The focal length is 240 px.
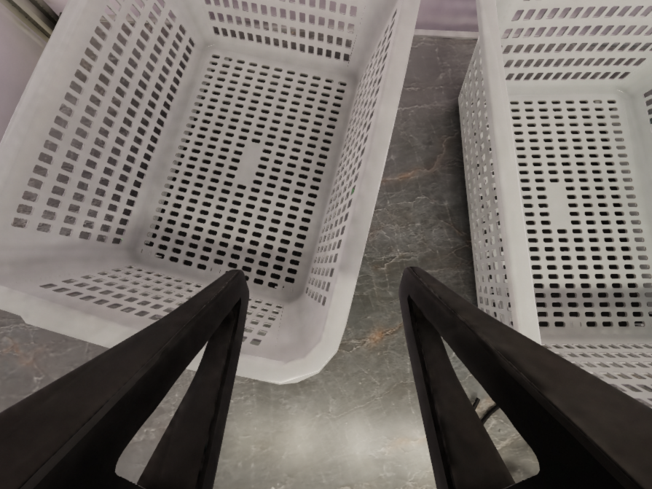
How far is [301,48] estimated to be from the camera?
11.76 inches

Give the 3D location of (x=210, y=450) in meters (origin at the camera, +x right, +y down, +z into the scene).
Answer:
(-0.032, 0.056, 0.065)

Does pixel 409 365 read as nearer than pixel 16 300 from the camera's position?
No

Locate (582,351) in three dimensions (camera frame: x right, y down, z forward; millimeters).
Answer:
(229, 96, 226)

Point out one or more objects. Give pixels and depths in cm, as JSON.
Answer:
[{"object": "white plastic basket", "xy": [3, 263], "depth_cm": 16.4}]

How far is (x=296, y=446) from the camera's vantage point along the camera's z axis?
0.780 feet

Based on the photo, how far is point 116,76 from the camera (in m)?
0.212

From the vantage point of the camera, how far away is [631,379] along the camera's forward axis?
0.189 m

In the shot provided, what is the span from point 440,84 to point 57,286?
42.1 cm

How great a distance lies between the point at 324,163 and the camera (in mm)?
273

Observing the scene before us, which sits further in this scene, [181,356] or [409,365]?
[409,365]

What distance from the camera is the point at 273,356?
6.05 inches

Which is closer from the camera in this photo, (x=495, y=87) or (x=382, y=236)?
(x=495, y=87)

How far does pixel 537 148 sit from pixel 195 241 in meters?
0.400

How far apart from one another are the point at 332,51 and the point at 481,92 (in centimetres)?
16.4

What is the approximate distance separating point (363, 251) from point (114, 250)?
0.250m

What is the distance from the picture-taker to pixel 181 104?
27.5 centimetres

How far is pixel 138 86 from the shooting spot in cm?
23.0
